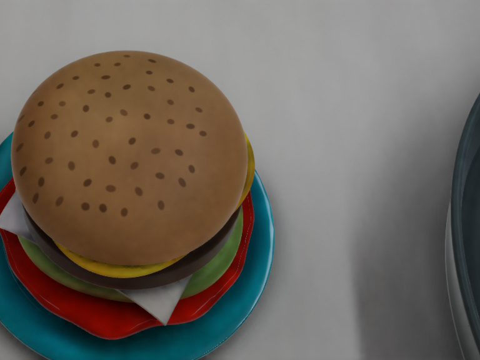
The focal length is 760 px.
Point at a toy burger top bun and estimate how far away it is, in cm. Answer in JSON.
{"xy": [147, 132], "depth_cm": 19.3}
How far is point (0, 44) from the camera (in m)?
0.29
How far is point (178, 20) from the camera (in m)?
0.31
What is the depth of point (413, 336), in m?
0.25
